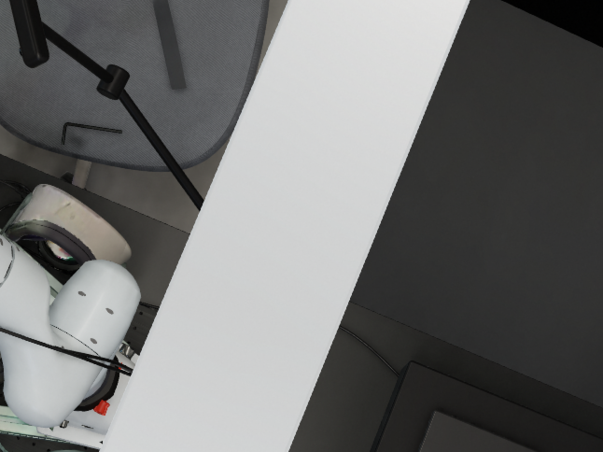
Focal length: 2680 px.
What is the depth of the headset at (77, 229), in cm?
403.1
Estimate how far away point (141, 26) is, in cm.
451.6
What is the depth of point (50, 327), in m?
3.716
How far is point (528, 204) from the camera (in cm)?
495.6
